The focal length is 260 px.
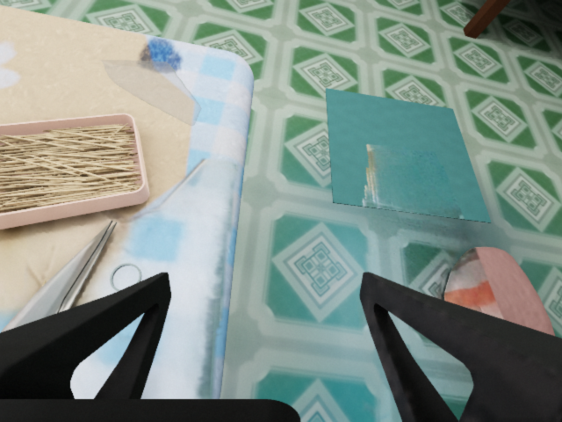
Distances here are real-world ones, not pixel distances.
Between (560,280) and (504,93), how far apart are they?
3.263ft

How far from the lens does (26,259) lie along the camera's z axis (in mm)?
169

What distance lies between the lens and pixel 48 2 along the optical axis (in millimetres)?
1014

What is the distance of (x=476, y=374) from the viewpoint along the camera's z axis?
0.065 metres

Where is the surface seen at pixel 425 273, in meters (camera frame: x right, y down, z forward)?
(0.469, 0.207, 0.914)

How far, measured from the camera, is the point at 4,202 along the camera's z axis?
0.553 feet

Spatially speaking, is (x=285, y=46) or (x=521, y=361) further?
(x=285, y=46)

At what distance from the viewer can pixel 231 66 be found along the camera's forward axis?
300 mm

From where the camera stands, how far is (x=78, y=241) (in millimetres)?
183

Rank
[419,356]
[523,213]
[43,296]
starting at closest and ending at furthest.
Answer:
[43,296] < [419,356] < [523,213]

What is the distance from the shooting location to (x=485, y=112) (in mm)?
1389

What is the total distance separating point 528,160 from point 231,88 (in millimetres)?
1551

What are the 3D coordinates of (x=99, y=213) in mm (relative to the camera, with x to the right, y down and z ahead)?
(-143, 2, 195)

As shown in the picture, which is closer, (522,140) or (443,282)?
(443,282)

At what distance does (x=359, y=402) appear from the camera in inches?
27.64

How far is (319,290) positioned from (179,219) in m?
0.660

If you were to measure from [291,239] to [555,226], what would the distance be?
1.108 metres
